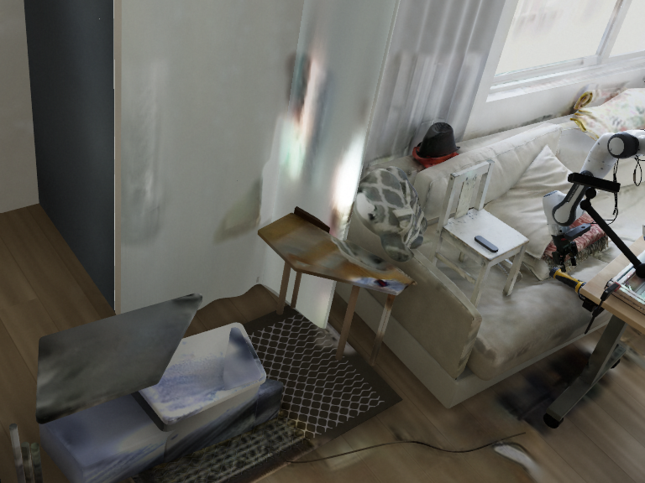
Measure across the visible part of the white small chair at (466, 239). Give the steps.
Physical size ≈ 35.5 cm
Edge pixels: (429, 256), (505, 223)
Size in the image = √((505 − 429)² + (256 − 223)²) = 83 px
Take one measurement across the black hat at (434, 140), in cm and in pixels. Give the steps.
Physical size ≈ 14.0 cm
Edge pixels: (429, 127), (440, 156)
Size in the image = √((440 − 429)² + (156 − 127)²) = 31 px
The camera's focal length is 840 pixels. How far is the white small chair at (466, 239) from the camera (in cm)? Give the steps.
Depth = focal length × physical size / size in the image = 840 × 35.5 / 83 = 359.3 cm
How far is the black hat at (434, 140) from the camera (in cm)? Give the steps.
Depth = focal length × physical size / size in the image = 840 × 14.0 / 31 = 379.4 cm
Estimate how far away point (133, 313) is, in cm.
303.5
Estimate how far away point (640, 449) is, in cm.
364.4
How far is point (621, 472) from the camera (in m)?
3.53
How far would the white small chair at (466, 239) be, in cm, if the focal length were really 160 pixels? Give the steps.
Depth = focal length × physical size / size in the image = 160 × 35.5 / 83 = 68.4 cm
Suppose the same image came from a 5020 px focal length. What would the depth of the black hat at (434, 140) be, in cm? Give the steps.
Depth = focal length × physical size / size in the image = 5020 × 14.0 / 31 = 2267.1 cm
